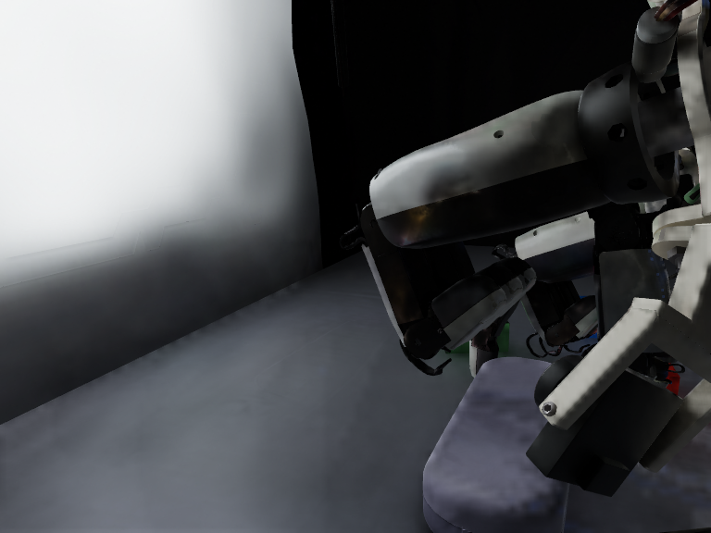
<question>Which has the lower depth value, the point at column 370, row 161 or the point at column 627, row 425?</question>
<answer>The point at column 627, row 425</answer>
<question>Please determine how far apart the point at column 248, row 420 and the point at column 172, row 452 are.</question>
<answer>55 mm</answer>
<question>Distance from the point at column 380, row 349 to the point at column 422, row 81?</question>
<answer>755 mm</answer>
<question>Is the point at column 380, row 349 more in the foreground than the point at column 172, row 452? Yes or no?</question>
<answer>No</answer>
